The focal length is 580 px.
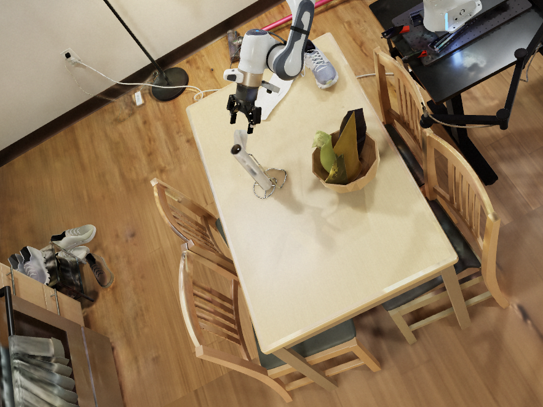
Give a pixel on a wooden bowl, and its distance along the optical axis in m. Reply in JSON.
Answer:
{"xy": [369, 171], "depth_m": 2.063}

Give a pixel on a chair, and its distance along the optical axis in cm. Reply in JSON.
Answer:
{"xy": [465, 259], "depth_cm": 223.3}

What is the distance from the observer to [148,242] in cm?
347.8

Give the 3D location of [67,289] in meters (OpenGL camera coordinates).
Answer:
(-1.132, -0.480, -3.329)

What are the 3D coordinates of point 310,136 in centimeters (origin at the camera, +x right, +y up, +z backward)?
(16.0, 27.5, -240.1)

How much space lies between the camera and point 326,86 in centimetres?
243.2

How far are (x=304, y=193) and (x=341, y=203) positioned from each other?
0.165 m

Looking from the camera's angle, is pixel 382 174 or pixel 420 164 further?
pixel 420 164

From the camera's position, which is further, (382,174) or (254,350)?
(254,350)

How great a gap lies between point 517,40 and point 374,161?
0.710 metres

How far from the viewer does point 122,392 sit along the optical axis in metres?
3.062

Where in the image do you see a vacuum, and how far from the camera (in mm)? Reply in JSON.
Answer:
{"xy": [318, 4], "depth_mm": 3775}

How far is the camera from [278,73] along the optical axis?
1941 millimetres

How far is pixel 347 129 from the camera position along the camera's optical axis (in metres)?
1.995

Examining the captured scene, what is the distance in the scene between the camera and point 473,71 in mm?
2138

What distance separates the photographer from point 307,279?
2.092m

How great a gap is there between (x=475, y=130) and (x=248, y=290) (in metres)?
1.583

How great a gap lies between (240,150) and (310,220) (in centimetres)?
37.3

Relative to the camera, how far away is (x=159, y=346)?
3108mm

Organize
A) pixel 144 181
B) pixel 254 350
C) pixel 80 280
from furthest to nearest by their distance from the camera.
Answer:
pixel 144 181 > pixel 80 280 > pixel 254 350

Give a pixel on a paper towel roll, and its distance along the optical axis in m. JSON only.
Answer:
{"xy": [244, 160], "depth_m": 2.164}
